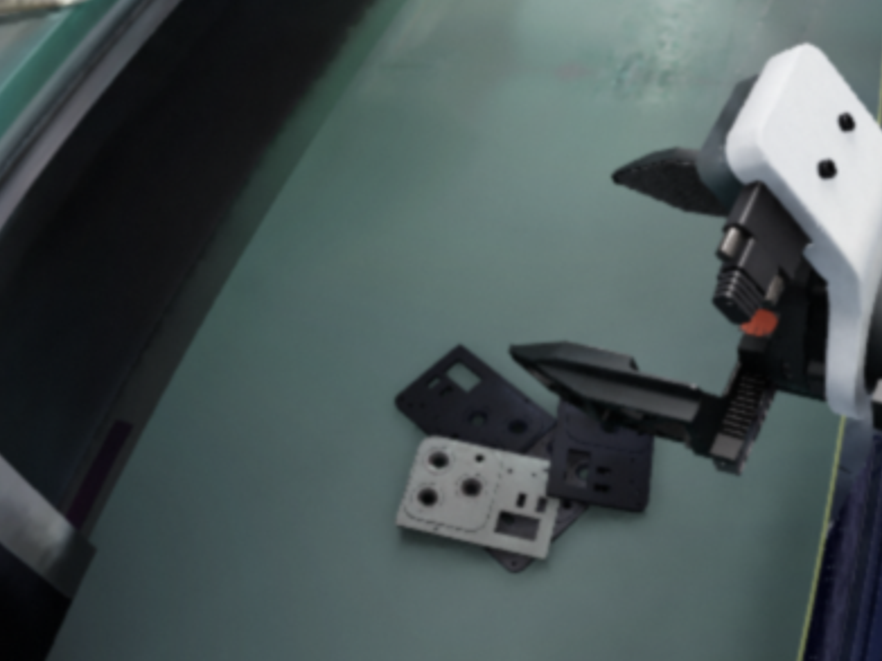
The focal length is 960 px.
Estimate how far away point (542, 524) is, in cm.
45.8
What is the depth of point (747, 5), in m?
0.669
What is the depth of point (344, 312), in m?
0.535
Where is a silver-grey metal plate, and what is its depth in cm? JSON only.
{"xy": [495, 492], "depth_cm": 46.3}
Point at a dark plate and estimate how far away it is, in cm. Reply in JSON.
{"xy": [592, 436], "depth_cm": 47.7}
